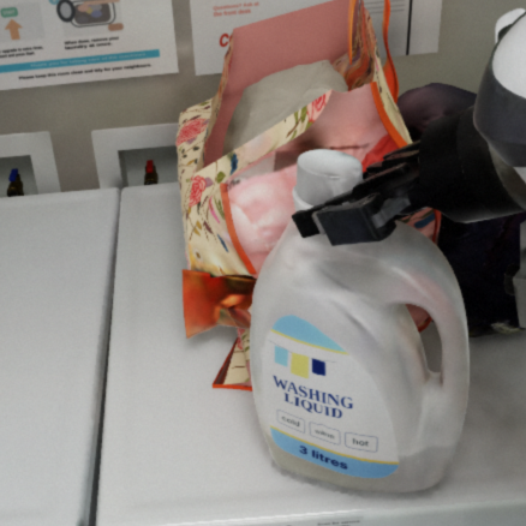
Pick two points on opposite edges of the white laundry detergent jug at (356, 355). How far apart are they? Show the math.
Physical span ≈ 18.0 cm
Endpoints: (250, 354), (469, 357)
Span in the image = √((469 - 250)² + (357 - 354)²) = 219 px
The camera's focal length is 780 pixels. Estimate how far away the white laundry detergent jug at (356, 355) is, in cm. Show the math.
Depth = focal length × physical span / span in the image = 780 × 18.0 / 219 = 64.1 cm
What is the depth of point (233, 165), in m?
0.761
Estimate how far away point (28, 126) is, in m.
1.369
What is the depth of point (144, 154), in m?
1.493
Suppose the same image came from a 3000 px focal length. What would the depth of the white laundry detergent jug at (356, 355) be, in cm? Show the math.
Depth = focal length × physical span / span in the image = 3000 × 18.0 / 219 = 246.6 cm
